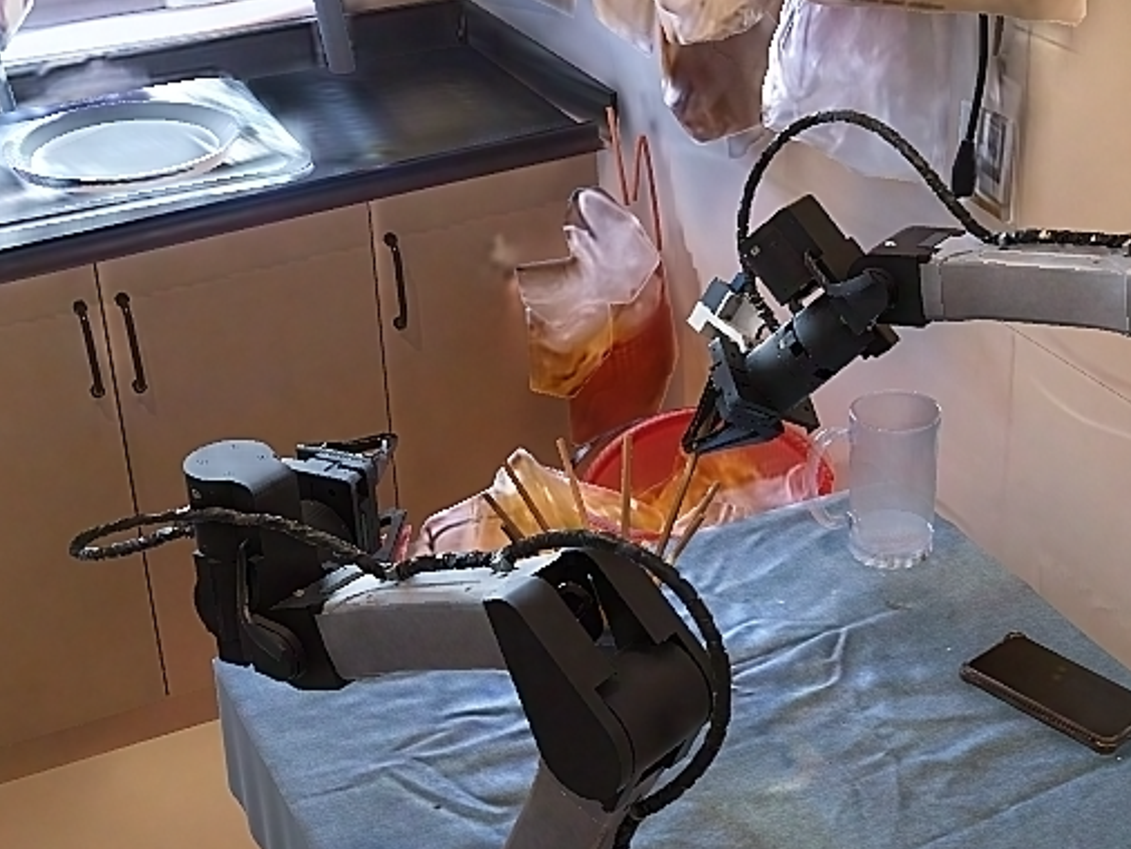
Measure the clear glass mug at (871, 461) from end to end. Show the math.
Physical size ≈ 16.4 cm
Endpoints: (863, 562), (877, 391)
Size in pixels = √((877 − 863)² + (562 − 391)²) = 172 px
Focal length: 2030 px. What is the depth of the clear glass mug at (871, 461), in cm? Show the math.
Depth = focal length × physical size / size in pixels = 2030 × 16.4 / 172 = 193.6 cm
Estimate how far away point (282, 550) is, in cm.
128.0
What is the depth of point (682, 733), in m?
1.12
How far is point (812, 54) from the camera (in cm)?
196.4
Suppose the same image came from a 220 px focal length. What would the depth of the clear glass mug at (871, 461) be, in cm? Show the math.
Depth = focal length × physical size / size in pixels = 220 × 16.4 / 172 = 21.0 cm
